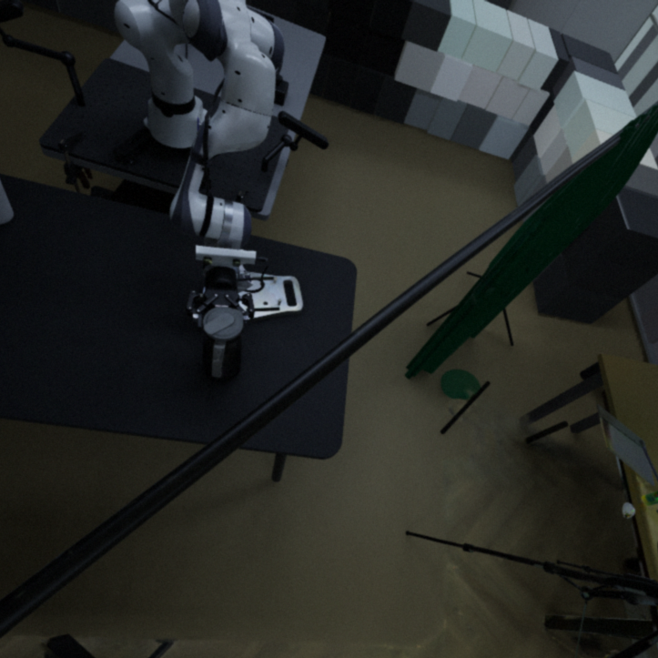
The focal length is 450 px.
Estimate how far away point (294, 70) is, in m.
1.905
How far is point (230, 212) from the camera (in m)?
1.075
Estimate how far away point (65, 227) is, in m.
1.281
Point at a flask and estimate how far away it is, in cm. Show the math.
Pixel: (217, 359)
Endpoints: (203, 357), (241, 357)
Size in pixels = 241 − 203 = 38 px
Physical size ≈ 8.9 cm
Depth = focal length × physical size / size in pixels = 450 × 8.9 / 38 = 105.4 cm
